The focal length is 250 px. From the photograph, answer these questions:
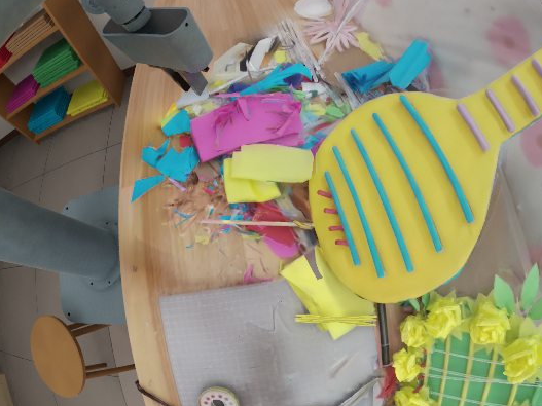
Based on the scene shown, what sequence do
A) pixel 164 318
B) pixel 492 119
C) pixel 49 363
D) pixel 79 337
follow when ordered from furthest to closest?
1. pixel 79 337
2. pixel 49 363
3. pixel 164 318
4. pixel 492 119

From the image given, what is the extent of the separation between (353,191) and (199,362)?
30.8 cm

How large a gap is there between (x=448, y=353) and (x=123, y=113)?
72.53 inches

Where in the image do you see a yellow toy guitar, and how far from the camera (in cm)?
(381,179), 25.3 cm

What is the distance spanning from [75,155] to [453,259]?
1888mm

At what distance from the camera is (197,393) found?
0.268 metres

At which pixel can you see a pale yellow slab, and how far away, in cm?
[264, 164], 33.6 cm

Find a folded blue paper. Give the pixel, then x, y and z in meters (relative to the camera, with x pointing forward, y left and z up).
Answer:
[413, 56], at (0.322, -0.246, 0.253)

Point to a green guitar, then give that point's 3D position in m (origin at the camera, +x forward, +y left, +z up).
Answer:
[475, 355], at (0.178, -0.242, -0.173)

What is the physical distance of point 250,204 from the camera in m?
0.354

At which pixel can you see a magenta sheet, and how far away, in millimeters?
(205,141), 367 millimeters

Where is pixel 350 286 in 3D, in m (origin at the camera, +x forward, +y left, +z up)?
(0.281, -0.098, -0.101)

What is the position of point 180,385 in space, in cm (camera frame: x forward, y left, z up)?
(27.1, 12.9, -26.5)

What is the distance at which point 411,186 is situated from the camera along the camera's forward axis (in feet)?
0.721

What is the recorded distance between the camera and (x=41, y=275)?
101.9cm

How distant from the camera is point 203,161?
0.360 metres

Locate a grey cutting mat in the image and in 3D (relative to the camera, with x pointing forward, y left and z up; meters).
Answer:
(265, 344), at (0.294, 0.005, -0.191)

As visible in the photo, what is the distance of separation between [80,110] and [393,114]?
1.895 meters

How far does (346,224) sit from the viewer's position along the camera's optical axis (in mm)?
287

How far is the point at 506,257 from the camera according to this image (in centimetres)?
18.4

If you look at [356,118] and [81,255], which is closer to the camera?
[356,118]

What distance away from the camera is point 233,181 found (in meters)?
0.343

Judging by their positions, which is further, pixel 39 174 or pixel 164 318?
pixel 39 174
